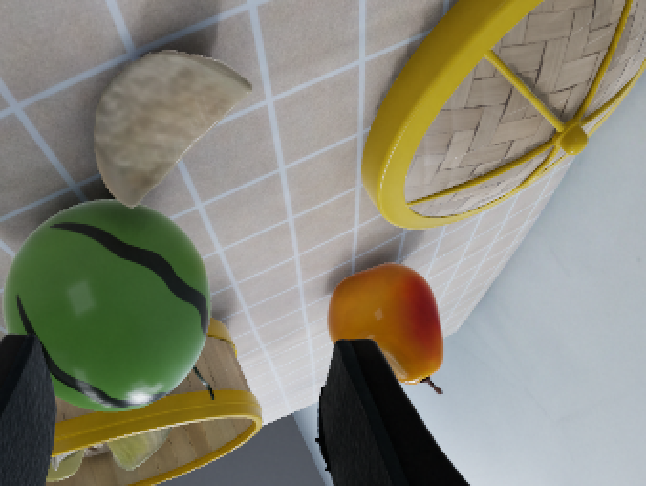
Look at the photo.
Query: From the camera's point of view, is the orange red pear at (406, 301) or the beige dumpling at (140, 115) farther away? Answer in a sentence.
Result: Comparing how far the beige dumpling at (140, 115) and the orange red pear at (406, 301) are from the camera, the farther is the orange red pear.
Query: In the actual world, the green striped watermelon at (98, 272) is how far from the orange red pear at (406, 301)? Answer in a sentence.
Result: Going straight from the green striped watermelon at (98, 272) to the orange red pear at (406, 301) covers 249 millimeters.
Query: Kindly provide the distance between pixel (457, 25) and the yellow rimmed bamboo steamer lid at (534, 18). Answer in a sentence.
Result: The real-world distance between pixel (457, 25) and the yellow rimmed bamboo steamer lid at (534, 18) is approximately 34 millimeters.
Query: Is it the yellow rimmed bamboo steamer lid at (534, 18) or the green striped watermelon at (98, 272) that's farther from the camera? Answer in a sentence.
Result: Between the yellow rimmed bamboo steamer lid at (534, 18) and the green striped watermelon at (98, 272), the object deeper in the scene is the yellow rimmed bamboo steamer lid.
